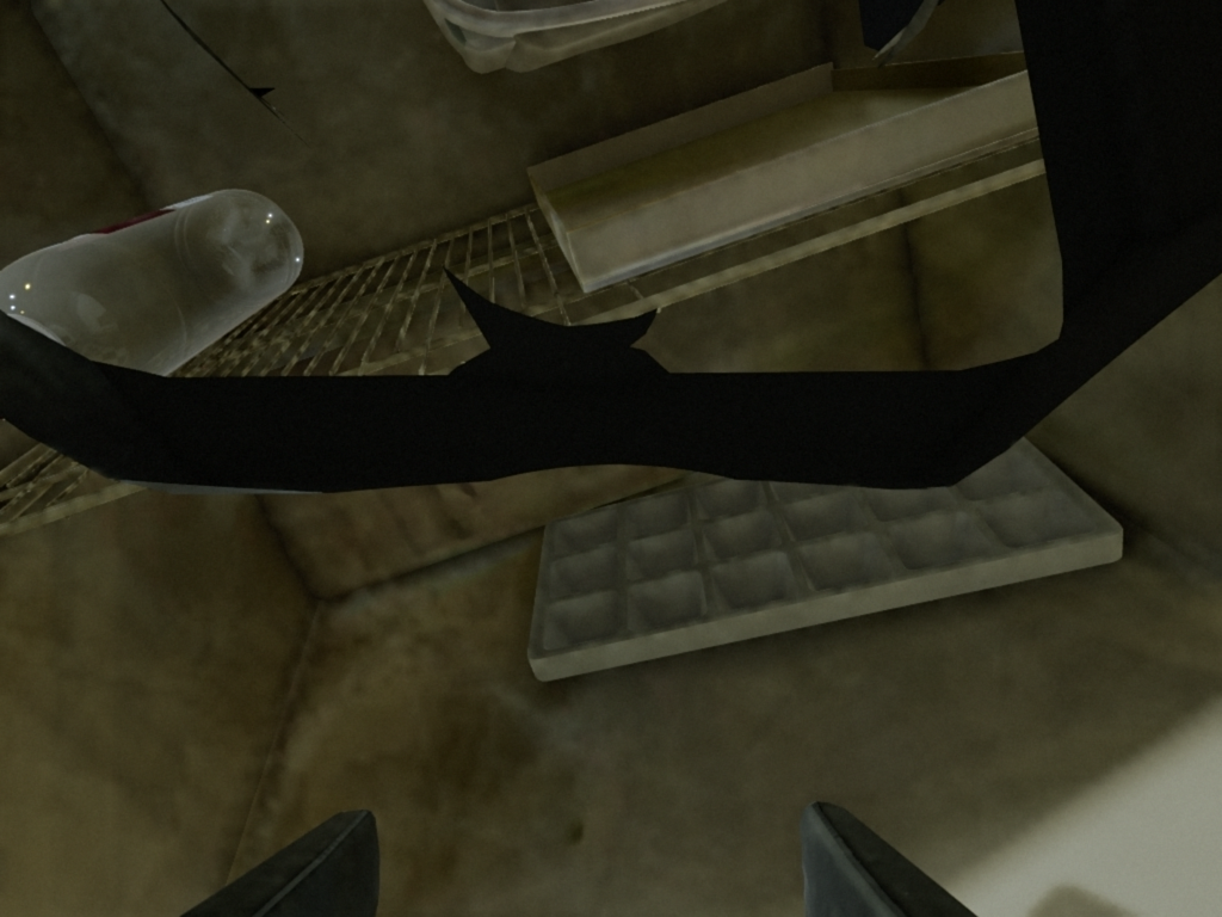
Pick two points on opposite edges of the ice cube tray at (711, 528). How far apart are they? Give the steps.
Physical size ≈ 25.0 cm
Opposite edges: (534, 600), (1078, 486)
Size in the image = √((1078 − 534)² + (600 − 486)²) = 556 px
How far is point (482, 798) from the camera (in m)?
0.28
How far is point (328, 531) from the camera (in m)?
0.41
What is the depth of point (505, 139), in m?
0.40
